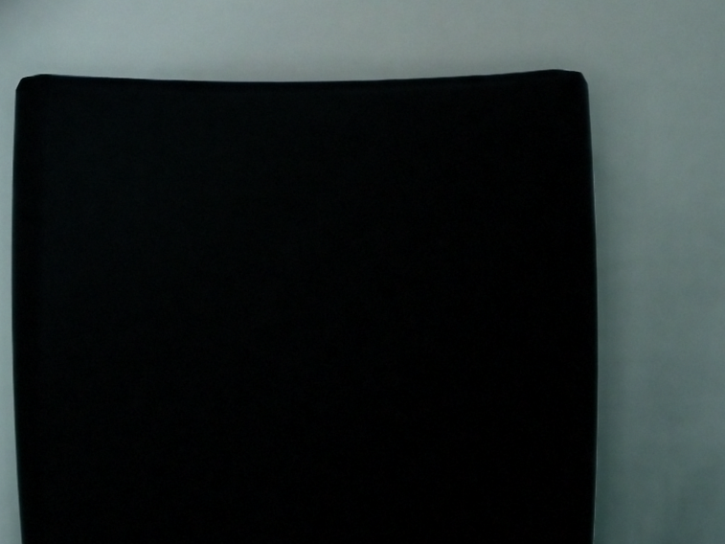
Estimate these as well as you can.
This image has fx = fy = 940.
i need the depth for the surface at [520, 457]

7.7 centimetres

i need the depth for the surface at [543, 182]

7.7 centimetres

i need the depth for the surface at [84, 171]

7.5 centimetres

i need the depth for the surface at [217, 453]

7.5 centimetres

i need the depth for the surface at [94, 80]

7.6 centimetres

